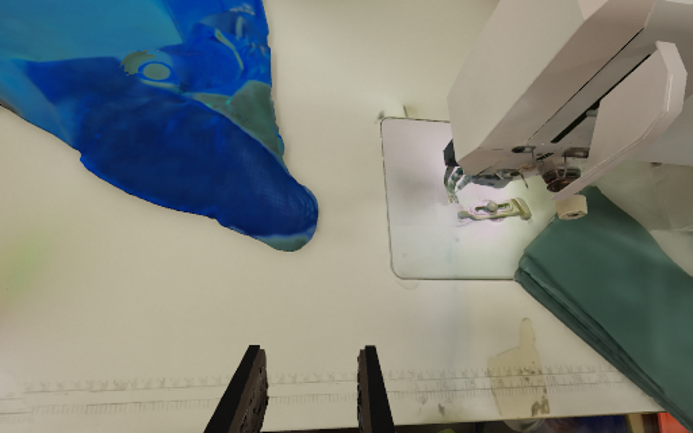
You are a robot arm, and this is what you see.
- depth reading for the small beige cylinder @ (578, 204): 30 cm
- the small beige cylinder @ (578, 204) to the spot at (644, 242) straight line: 20 cm
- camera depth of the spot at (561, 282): 40 cm
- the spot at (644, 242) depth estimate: 44 cm
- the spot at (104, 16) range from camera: 42 cm
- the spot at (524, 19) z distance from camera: 24 cm
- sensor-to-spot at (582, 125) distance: 27 cm
